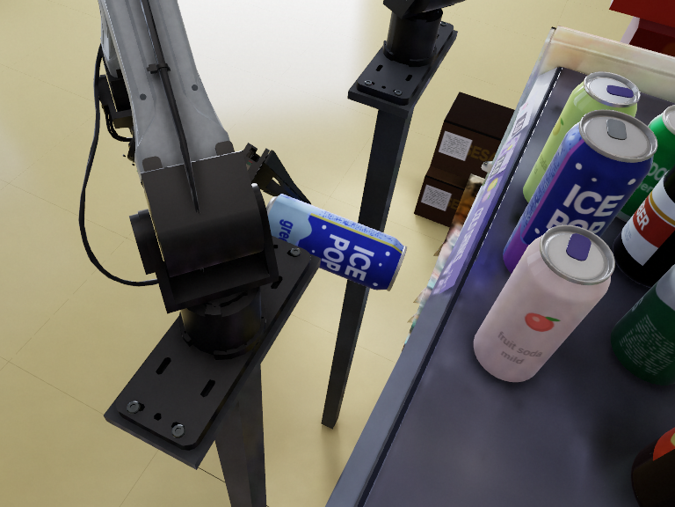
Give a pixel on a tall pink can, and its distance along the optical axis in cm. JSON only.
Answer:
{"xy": [531, 302], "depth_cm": 37.7}

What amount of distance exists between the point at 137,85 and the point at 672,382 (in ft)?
1.564

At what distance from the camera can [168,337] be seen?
16.94 inches

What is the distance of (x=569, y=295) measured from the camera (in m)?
0.356

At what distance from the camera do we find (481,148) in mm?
2042

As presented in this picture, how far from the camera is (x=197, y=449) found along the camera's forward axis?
389 mm

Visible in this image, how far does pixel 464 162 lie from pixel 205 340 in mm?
1858

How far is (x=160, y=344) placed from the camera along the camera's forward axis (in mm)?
426

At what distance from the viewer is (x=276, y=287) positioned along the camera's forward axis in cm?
48.2

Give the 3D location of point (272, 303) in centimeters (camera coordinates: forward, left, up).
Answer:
(45.9, 5.5, -4.2)

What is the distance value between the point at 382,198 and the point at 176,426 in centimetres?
58.7

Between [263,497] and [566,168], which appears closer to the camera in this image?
[566,168]

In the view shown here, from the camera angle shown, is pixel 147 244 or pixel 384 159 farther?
pixel 384 159

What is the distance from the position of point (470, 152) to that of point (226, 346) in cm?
182.0

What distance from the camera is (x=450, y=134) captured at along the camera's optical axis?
6.737ft

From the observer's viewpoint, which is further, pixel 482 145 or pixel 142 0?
pixel 482 145

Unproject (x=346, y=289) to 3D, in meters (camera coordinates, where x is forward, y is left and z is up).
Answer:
(1.131, -0.018, -0.074)

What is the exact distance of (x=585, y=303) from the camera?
360 mm
